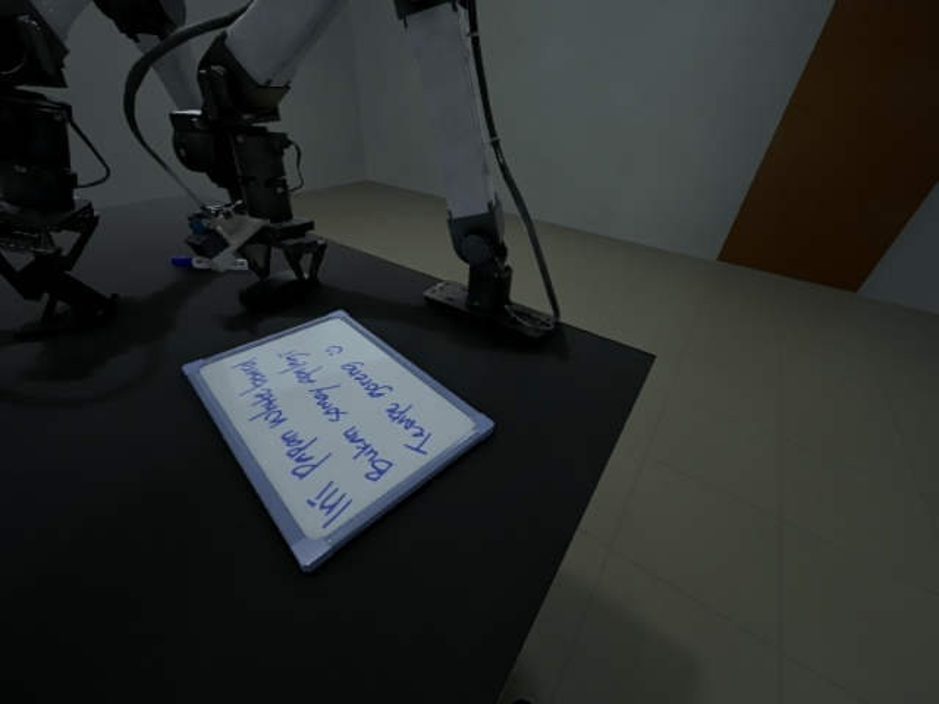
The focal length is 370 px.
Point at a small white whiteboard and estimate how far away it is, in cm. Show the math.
Position in the image: (361, 426)
Edge pixels: (243, 470), (416, 366)
Size in pixels = sqrt((416 - 243)^2 + (470 - 366)^2) = 202 px
Physical size: about 19.5 cm
Distance = focal length * physical size / size in pixels = 370 * 19.5 / 202 = 35.7 cm
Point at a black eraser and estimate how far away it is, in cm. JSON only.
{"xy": [285, 283], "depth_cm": 56.2}
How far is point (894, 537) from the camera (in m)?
1.11
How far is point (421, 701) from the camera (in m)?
0.21
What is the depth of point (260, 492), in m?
0.30
